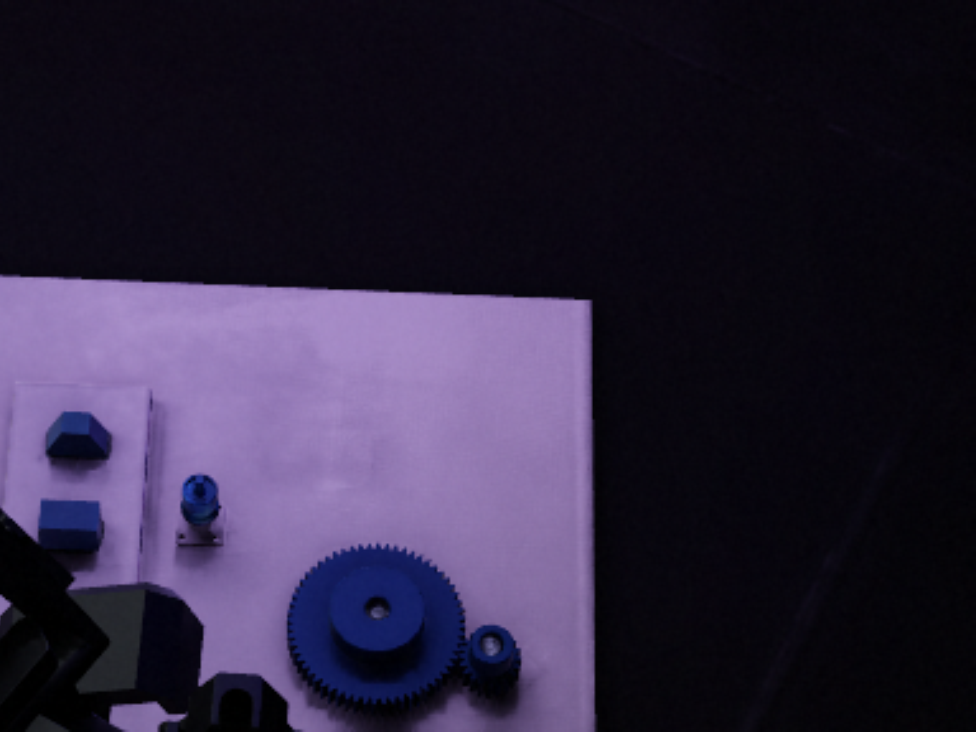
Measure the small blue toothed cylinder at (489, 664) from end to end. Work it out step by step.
True size ≈ 2.6 cm
Endpoints: (489, 625), (489, 698)
Size in pixels = 698 - 625 = 73 px
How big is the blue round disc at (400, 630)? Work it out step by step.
True size ≈ 6.2 cm
Endpoints: (287, 630), (465, 630)
Size in pixels = 465 - 287 = 178 px
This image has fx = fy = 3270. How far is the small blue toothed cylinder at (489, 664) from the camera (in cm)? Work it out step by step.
Depth = focal length × true size / size in pixels = 3270 × 2.6 / 73 = 116.5 cm
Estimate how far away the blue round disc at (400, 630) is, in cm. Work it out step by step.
Depth = focal length × true size / size in pixels = 3270 × 6.2 / 178 = 113.9 cm
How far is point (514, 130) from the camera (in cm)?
126.4
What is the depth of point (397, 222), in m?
1.241
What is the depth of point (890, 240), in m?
1.242
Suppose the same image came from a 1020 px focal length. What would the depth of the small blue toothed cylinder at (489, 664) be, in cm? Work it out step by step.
Depth = focal length × true size / size in pixels = 1020 × 2.6 / 73 = 36.3 cm
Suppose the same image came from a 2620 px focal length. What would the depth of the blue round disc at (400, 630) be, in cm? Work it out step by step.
Depth = focal length × true size / size in pixels = 2620 × 6.2 / 178 = 91.3 cm
